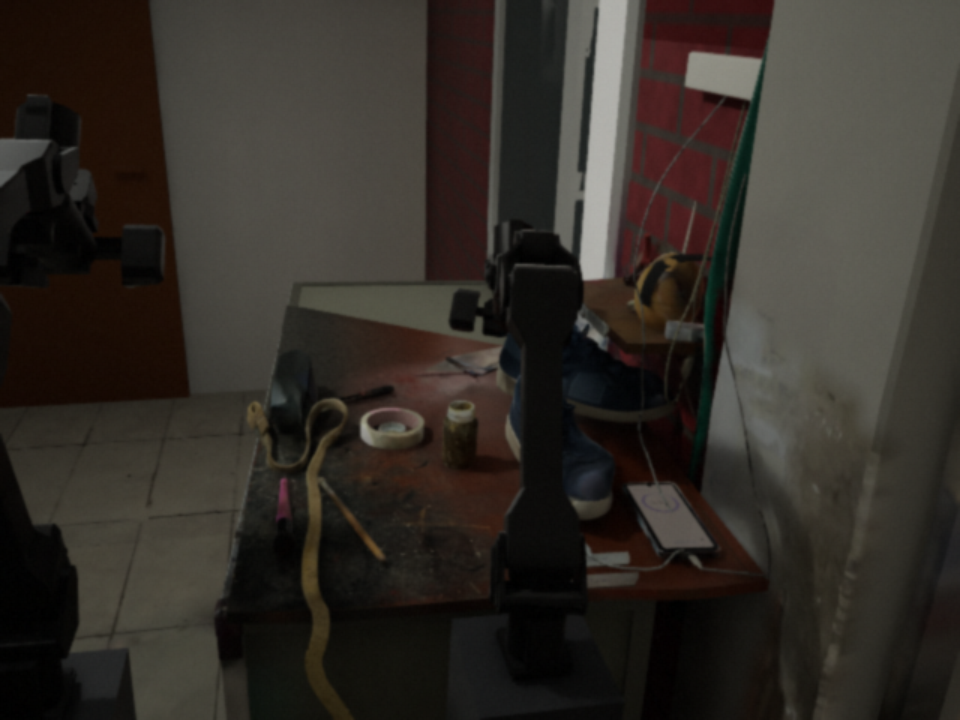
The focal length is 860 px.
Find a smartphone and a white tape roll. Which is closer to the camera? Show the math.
Smartphone: at (662, 521), depth ≈ 108.9 cm
White tape roll: at (399, 437), depth ≈ 124.0 cm
Depths: 108.9 < 124.0
Answer: smartphone
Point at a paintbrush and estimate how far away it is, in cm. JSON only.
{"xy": [374, 551], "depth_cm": 99.8}
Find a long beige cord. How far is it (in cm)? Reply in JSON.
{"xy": [320, 689], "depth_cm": 88.6}
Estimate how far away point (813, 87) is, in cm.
89.3
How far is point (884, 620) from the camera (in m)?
0.911
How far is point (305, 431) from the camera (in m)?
1.269
